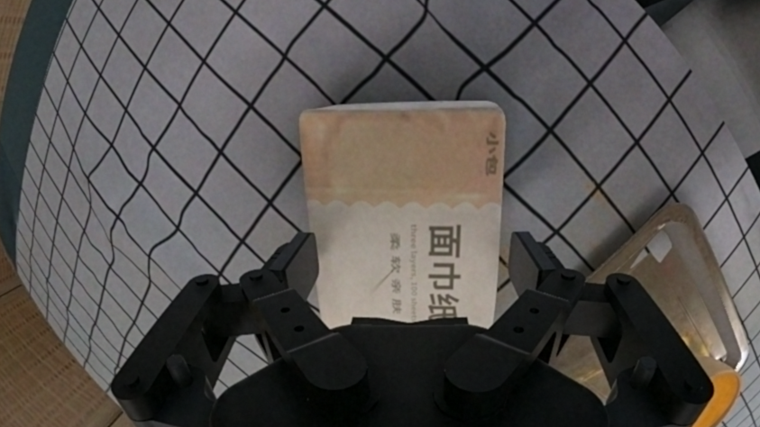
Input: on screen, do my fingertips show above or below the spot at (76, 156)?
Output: below
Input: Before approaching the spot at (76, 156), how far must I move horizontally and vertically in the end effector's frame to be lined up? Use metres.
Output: left by 0.314 meters and up by 0.037 meters
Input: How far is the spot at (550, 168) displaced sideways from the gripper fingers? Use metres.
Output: right by 0.078 meters
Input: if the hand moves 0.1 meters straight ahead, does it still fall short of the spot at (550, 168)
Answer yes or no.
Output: no
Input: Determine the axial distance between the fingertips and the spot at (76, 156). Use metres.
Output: 0.069 meters
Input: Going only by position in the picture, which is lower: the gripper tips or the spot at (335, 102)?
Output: the gripper tips
